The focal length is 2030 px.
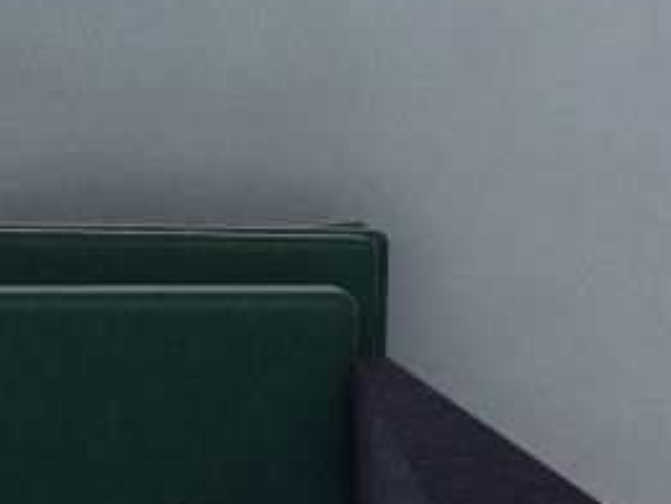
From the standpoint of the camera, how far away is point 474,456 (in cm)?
10.7

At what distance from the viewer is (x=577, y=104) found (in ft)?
0.588

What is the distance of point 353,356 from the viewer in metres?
0.121

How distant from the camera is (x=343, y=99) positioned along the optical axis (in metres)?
0.177

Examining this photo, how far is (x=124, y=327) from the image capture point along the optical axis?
4.69 inches

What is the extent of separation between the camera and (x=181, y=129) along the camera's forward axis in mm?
176

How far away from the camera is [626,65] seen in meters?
0.180

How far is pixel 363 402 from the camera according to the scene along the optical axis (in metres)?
0.118

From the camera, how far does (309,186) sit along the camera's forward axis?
17.8cm
